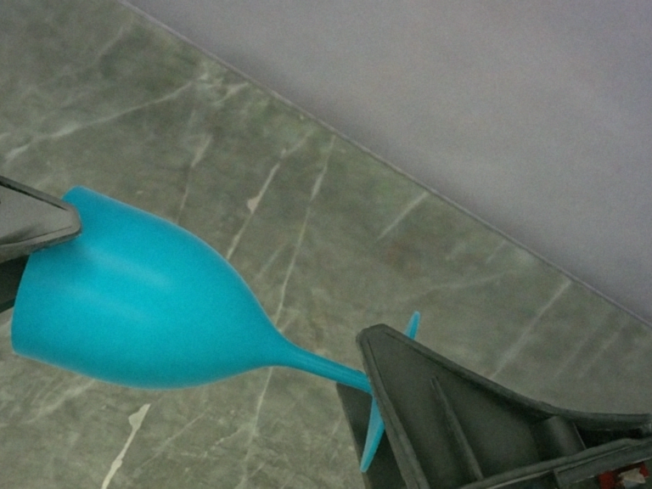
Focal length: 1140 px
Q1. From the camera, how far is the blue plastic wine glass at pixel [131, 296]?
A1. Estimated at 48.1 cm.

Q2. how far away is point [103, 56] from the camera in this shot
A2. Its depth is about 90.2 cm.

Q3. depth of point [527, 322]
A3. Its depth is about 97.5 cm.

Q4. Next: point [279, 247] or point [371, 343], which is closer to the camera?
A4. Point [371, 343] is closest.

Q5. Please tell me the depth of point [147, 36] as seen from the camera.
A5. Estimated at 91.9 cm.

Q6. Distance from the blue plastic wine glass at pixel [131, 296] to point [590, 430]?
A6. I get 19.9 cm.

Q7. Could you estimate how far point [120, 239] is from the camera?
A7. I'd estimate 48.9 cm.

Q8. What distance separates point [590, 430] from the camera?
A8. 47.0 cm, roughly.

